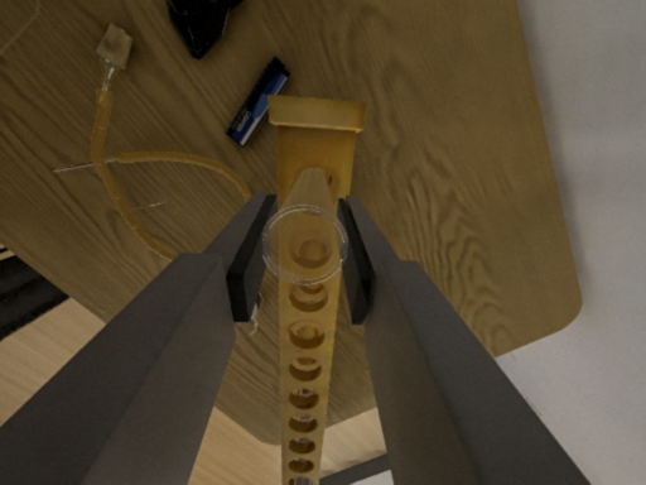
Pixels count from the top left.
My hand camera: how far up or down to the lighter at (x=269, y=85) from my aim?
Answer:
0.051 m up
Aligning with the wooden test tube rack at (x=302, y=323). Lateral correction? Vertical correction?
Answer:
0.014 m to the left and 0.182 m down
The wooden test tube rack at (x=302, y=323): how far in front of the fingers, along the direction the hand points?
Answer:
around 0.105 m
